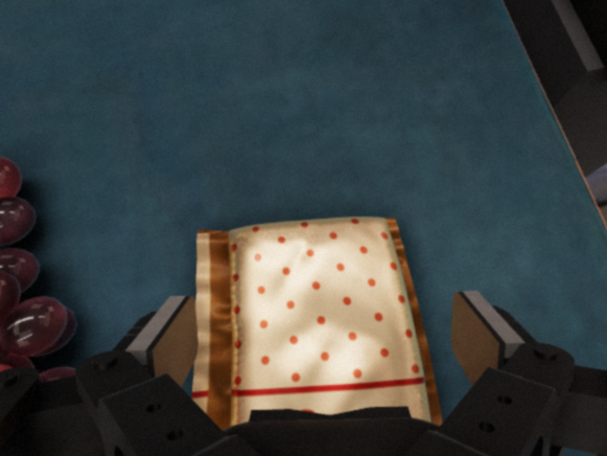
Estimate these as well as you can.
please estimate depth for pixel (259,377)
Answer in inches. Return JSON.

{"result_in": 6.1}

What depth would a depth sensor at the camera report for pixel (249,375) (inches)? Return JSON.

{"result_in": 6.1}

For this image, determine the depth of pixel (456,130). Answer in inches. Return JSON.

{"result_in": 8.2}

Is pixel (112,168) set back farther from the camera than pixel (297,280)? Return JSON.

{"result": true}

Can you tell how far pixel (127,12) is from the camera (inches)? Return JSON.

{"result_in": 9.2}

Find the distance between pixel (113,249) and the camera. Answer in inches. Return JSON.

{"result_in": 7.8}

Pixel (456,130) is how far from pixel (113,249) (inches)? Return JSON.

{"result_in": 6.6}

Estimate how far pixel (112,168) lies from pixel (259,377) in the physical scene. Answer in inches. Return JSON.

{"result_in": 4.7}

